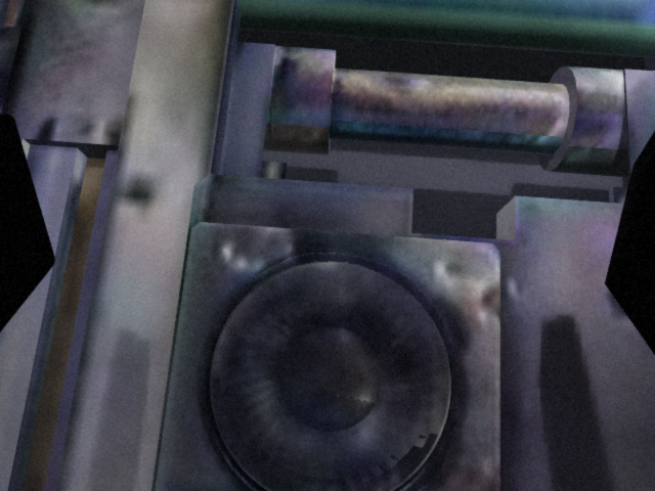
(1) What is the distance between the camera and the grey round disc at (x=284, y=364), in mm? Return JSON.
Solution: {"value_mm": 103}
(2) Estimate the true distance between the grey round disc at (x=284, y=364) and the spot at (x=585, y=359). In mm, please. Return JSON.
Solution: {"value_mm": 63}
(3) From the camera, how far is the spot at (x=585, y=359), in mm? Return JSON.
Solution: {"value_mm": 115}
(4) Who's closer to the camera, the spot at (x=473, y=453) or the spot at (x=441, y=236)? Return JSON.
Solution: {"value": "spot at (x=473, y=453)"}
(5) Looking at this photo, what's the depth of the spot at (x=215, y=402), in mm? Return JSON.
Solution: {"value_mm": 102}
